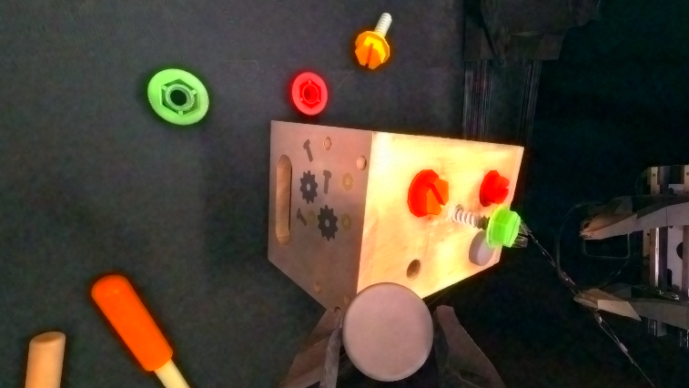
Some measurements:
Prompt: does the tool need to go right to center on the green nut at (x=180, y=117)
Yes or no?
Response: No

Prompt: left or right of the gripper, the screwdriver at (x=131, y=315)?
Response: Hmm, left.

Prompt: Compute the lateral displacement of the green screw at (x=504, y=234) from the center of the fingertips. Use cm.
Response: My estimate is 8.7 centimetres right.

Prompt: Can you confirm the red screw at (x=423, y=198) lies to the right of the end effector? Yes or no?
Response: Yes

